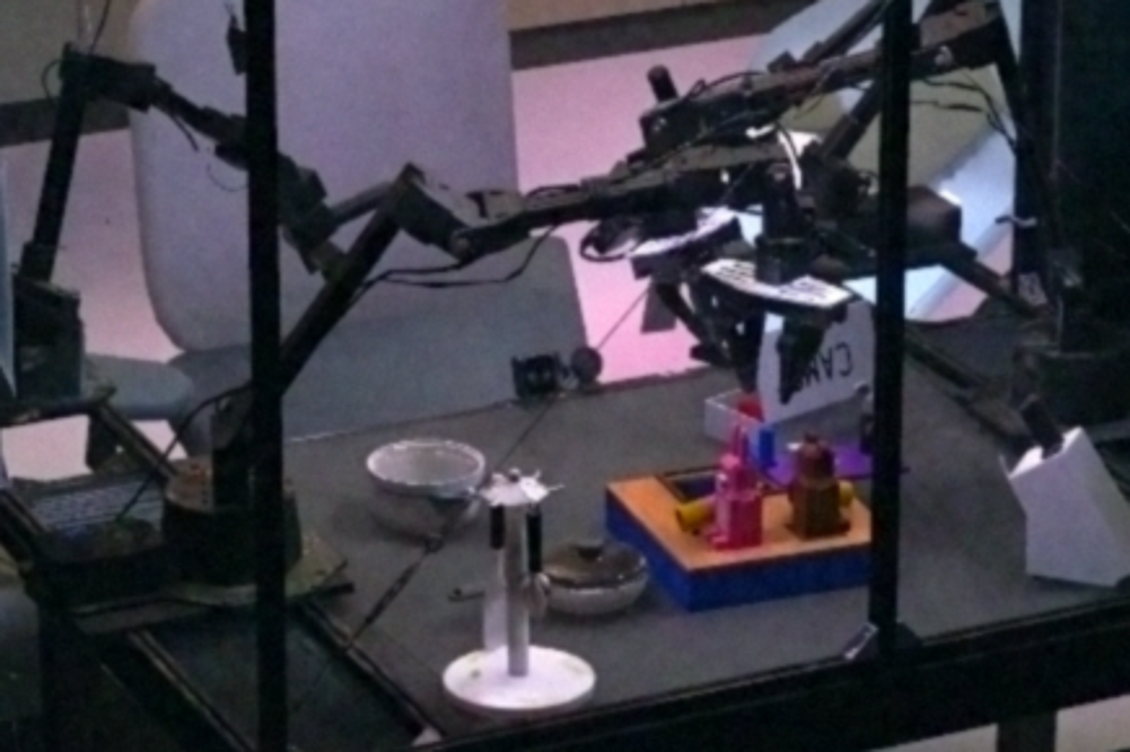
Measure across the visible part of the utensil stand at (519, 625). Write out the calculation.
Physical span ≈ 22.0 cm
Edges: (519, 472), (519, 717)
Apparent span = 717 − 472 = 245 px
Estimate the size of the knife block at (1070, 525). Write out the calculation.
Physical span ≈ 15.4 cm
Edges: (1026, 451), (1107, 588)
Apparent span = √((1107 − 1026)² + (588 − 451)²) = 159 px
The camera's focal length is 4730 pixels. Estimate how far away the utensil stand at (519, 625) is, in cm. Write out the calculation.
Distance from the camera = focal length × physical span ÷ apparent span = 4730 × 22.0 ÷ 245 = 424.7 cm
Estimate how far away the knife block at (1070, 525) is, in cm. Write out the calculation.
Distance from the camera = focal length × physical span ÷ apparent span = 4730 × 15.4 ÷ 159 = 458.1 cm
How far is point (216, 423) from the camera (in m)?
4.476
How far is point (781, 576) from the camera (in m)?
4.491
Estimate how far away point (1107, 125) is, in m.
5.009
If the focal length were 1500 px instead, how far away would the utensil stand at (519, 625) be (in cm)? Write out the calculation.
Distance from the camera = focal length × physical span ÷ apparent span = 1500 × 22.0 ÷ 245 = 134.7 cm
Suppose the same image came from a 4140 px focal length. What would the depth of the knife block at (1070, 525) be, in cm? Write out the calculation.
Distance from the camera = focal length × physical span ÷ apparent span = 4140 × 15.4 ÷ 159 = 401.0 cm
